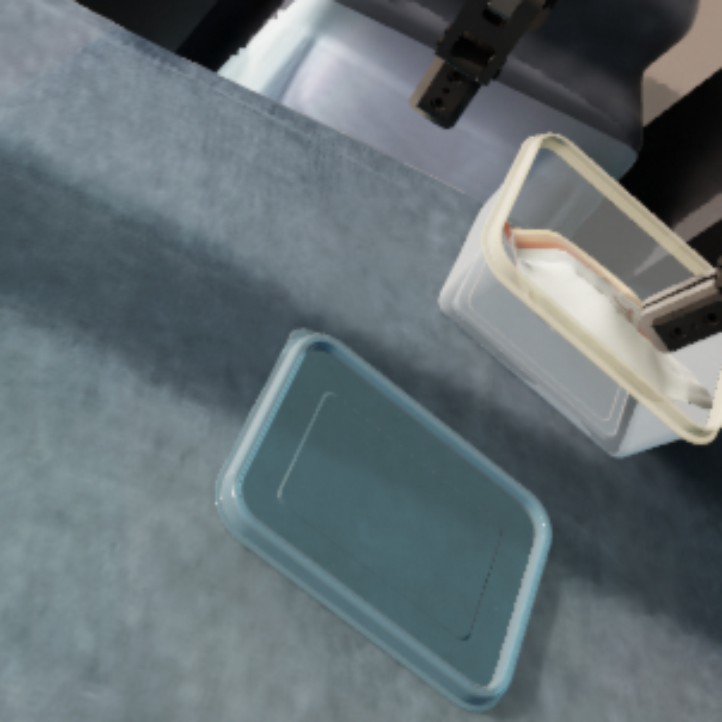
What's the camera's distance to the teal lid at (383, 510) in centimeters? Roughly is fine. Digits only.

61

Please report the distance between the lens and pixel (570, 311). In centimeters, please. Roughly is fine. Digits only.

66

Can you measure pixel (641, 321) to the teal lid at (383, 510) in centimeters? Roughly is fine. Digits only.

14

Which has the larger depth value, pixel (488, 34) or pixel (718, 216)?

pixel (718, 216)

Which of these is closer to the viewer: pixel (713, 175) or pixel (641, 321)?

pixel (641, 321)

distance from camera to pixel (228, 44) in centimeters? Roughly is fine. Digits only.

93

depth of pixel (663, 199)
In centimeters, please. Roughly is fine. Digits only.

105

